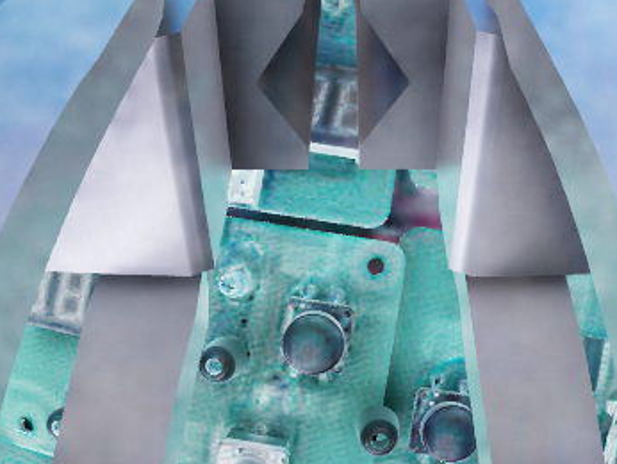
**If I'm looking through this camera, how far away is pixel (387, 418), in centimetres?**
Approx. 11.2 centimetres

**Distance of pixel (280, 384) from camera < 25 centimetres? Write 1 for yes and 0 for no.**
1

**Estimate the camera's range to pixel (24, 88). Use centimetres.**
Approx. 3.1 centimetres

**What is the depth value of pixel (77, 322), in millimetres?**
Approx. 113 millimetres

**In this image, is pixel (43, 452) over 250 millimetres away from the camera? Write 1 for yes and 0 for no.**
0

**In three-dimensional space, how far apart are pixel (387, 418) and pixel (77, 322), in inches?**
Approx. 2.1 inches

